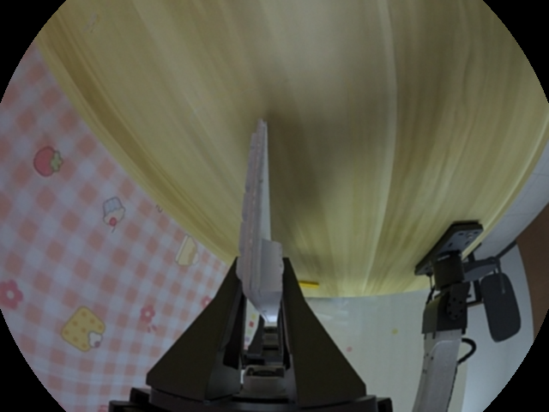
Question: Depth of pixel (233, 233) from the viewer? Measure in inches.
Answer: 13.7

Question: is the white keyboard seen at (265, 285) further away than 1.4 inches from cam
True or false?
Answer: true

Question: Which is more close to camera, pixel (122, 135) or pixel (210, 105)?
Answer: pixel (210, 105)

